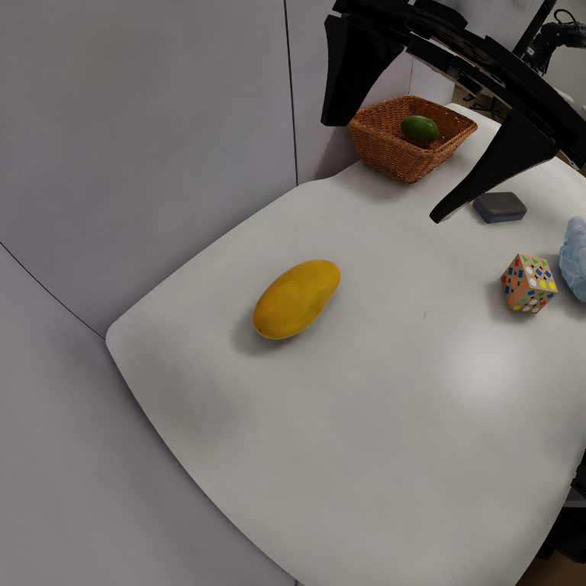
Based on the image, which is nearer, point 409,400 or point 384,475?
point 384,475

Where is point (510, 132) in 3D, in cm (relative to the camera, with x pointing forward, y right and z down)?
(7.7, 8.6, -6.3)

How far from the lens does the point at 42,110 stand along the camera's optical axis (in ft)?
0.46

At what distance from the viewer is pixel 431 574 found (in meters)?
0.16

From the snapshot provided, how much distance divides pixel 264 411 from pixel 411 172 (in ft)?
1.39

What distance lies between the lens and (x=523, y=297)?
0.28m

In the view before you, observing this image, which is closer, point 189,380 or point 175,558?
point 175,558

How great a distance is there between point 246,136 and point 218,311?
0.752 ft

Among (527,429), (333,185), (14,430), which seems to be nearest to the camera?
(14,430)

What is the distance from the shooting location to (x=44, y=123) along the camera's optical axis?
0.15m

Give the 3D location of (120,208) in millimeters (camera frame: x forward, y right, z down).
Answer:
(266, -190, -93)

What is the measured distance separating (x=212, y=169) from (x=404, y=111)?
49.1cm

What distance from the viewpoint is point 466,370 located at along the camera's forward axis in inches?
10.82

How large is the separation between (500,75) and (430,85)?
0.76 metres

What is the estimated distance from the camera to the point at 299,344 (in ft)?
1.01

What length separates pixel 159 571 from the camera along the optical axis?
8.4 cm

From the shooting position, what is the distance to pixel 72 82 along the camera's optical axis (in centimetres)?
14.5

